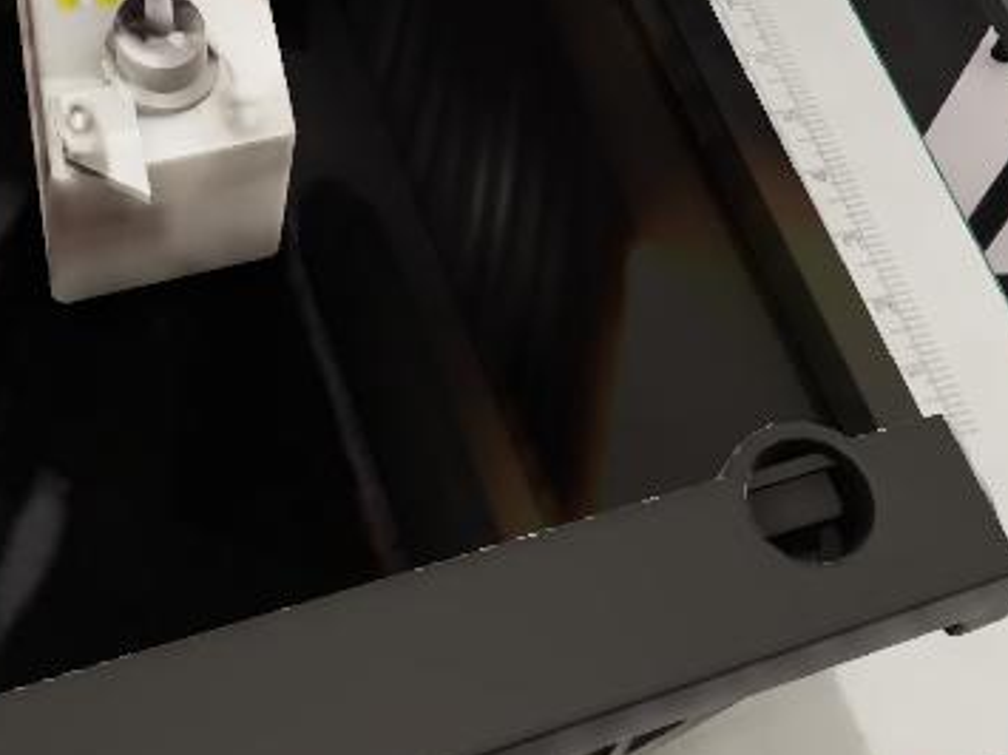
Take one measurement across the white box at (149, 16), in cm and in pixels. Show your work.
Physical size ≈ 7.0 cm
Opposite edges: (20, 32), (269, 3)
Size in pixels = √((269 - 20)² + (32 - 3)²) = 251 px
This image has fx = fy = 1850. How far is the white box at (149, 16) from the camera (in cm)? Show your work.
Depth = focal length · physical size / size in pixels = 1850 · 7.0 / 251 = 51.6 cm
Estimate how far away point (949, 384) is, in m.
0.579
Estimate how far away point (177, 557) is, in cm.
47.5
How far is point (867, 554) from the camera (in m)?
0.321
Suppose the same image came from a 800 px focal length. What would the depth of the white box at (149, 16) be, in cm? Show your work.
Depth = focal length · physical size / size in pixels = 800 · 7.0 / 251 = 22.3 cm
